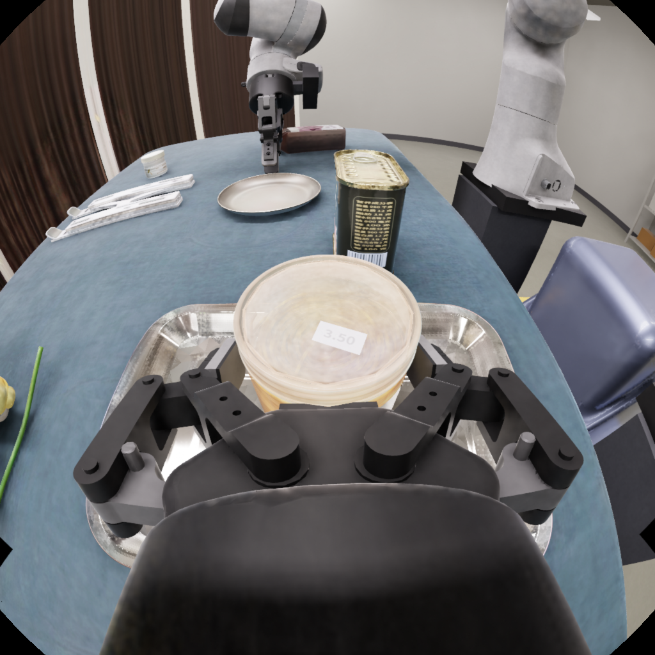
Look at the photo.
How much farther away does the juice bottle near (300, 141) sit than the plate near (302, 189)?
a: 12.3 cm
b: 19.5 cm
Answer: a
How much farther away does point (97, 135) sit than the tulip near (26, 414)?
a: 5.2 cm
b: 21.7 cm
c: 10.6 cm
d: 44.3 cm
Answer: d
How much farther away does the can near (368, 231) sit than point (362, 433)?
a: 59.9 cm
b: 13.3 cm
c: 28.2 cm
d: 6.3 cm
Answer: b
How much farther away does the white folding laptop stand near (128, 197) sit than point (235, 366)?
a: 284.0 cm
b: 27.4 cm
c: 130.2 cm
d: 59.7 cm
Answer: b
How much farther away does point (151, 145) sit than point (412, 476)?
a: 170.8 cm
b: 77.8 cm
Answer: b
